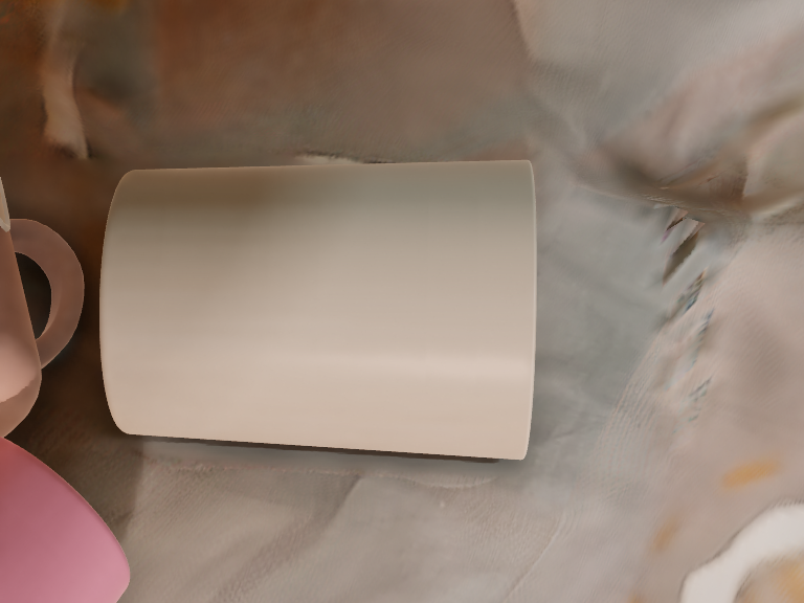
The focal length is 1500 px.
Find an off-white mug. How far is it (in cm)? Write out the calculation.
Pixel: (297, 326)
Endpoints: (99, 309), (537, 309)
Size in pixels = 537 - 99 = 438 px
Real size ~ 11.0 cm
Distance from the camera = focal length * real size / size in pixels = 1500 * 11.0 / 438 = 37.7 cm
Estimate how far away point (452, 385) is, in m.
0.378
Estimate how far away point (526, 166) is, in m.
0.397
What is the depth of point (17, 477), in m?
0.371
